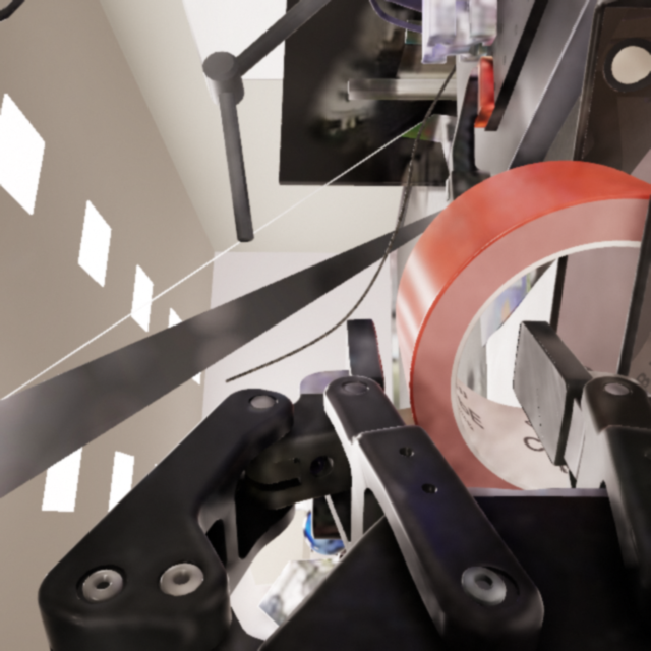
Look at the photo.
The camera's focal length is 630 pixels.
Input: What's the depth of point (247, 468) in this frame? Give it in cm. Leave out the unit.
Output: 12
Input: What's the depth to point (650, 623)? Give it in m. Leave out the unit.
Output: 0.07
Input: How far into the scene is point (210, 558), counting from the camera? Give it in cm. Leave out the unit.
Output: 8
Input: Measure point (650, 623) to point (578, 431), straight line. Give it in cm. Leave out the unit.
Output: 6
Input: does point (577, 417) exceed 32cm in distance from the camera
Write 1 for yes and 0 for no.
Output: 0
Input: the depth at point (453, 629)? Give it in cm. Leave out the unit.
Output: 7
